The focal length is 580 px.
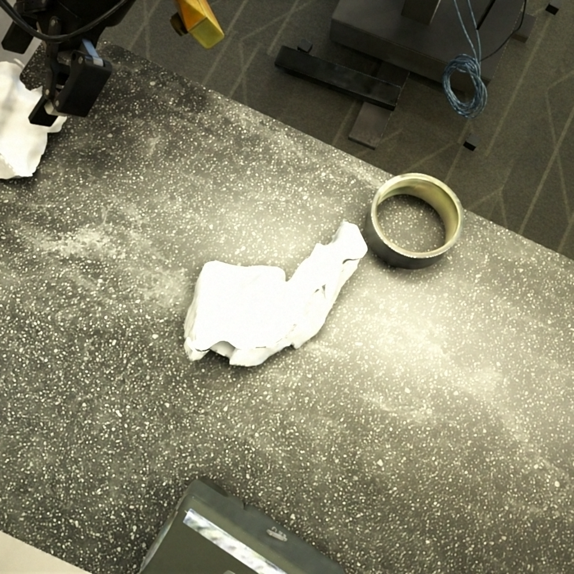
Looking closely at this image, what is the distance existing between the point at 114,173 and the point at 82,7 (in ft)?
0.561

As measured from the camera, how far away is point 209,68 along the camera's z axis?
1566mm

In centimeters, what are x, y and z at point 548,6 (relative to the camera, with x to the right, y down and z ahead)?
(72.5, -77.8, 159.7)

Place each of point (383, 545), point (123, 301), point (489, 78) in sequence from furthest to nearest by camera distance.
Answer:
point (489, 78) > point (123, 301) > point (383, 545)

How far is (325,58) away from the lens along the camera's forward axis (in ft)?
5.173

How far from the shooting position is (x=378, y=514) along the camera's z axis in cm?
53.6

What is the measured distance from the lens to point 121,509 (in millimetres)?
533

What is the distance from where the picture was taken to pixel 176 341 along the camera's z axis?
0.564m

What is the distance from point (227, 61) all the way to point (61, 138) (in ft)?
3.522

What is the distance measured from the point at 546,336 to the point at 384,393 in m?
0.172

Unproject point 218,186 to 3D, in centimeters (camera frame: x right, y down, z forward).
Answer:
(-7.1, -10.4, 59.6)

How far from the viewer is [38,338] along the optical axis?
1.846 feet

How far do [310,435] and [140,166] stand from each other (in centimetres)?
32.3

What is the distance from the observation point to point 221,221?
589mm

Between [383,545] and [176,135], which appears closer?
[383,545]

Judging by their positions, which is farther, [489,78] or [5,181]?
[489,78]

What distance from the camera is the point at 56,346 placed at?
0.561 meters

